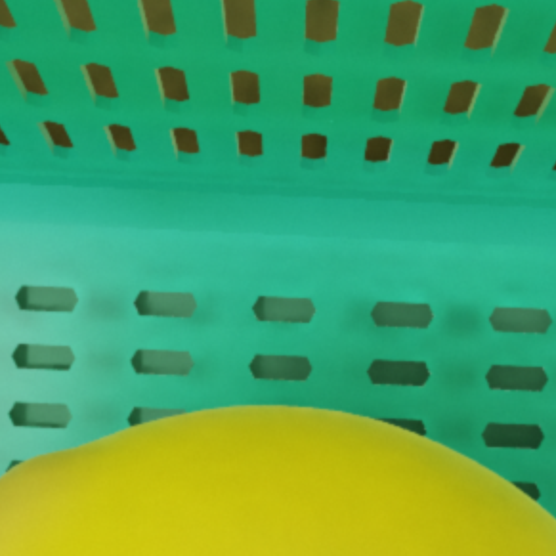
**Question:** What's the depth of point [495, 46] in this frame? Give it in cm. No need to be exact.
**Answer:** ~12 cm

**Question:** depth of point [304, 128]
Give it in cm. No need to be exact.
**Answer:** ~15 cm

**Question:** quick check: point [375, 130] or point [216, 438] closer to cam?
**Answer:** Point [216, 438]

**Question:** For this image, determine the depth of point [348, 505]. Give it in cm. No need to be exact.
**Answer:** ~9 cm

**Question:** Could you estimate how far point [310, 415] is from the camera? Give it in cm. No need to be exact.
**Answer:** ~10 cm

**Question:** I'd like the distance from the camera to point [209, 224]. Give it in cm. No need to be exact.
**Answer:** ~17 cm

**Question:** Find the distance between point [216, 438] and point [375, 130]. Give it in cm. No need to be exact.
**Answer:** ~6 cm

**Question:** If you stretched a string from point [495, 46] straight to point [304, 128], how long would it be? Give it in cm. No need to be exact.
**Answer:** ~3 cm

